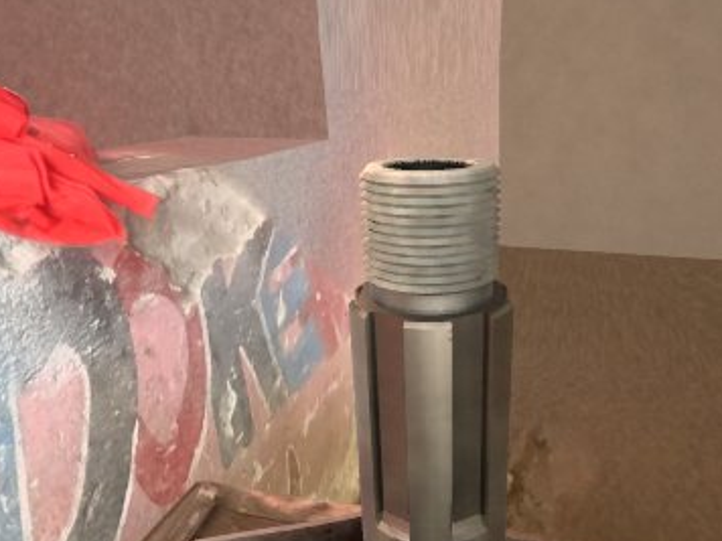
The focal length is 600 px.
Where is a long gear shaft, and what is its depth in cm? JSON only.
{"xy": [400, 325], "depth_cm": 6.8}
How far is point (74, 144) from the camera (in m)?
0.557
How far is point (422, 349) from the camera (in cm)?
6.7
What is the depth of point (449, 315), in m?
0.068
